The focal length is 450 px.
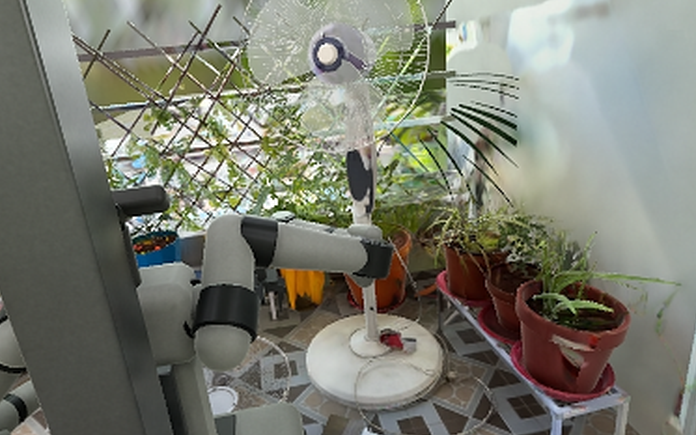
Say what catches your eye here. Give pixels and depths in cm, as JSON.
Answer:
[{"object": "fan", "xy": [278, 28], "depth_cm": 98.6}, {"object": "reddish-brown pot", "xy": [545, 355], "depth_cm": 101.3}, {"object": "red saucer", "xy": [515, 353], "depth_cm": 113.3}]

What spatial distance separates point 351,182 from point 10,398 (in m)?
0.871

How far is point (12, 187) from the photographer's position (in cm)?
40.2

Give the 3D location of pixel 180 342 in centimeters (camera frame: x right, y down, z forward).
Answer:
(-24.7, 18.2, 65.8)

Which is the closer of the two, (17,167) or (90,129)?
(17,167)

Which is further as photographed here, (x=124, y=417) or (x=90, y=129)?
(x=124, y=417)

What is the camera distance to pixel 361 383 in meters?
1.281

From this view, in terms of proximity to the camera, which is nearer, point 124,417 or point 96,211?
point 96,211

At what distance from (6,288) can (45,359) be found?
9.0 centimetres

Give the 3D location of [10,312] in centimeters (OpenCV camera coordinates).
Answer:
(-34.7, 9.8, 44.4)

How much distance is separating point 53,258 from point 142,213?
198mm

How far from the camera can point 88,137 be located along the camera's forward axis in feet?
1.515

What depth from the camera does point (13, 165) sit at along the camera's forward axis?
0.396m

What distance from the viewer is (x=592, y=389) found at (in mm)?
1046

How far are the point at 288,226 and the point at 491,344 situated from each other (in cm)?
70.8

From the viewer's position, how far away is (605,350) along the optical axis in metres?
0.954

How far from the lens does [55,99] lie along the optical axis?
391 mm

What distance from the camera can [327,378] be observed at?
1315mm
